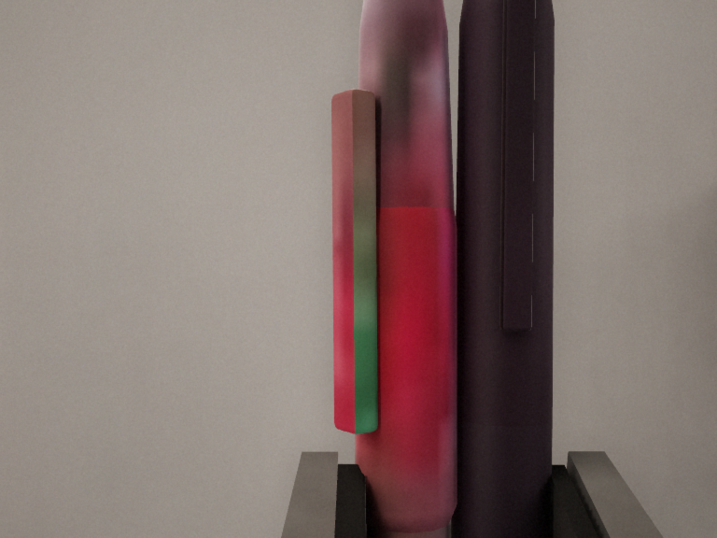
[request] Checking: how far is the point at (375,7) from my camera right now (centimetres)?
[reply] 8 centimeters.
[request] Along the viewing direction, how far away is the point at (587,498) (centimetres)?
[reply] 8 centimeters.
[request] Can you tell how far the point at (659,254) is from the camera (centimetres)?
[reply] 14 centimeters.
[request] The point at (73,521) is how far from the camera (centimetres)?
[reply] 14 centimeters.
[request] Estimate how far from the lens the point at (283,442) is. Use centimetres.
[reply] 14 centimeters.
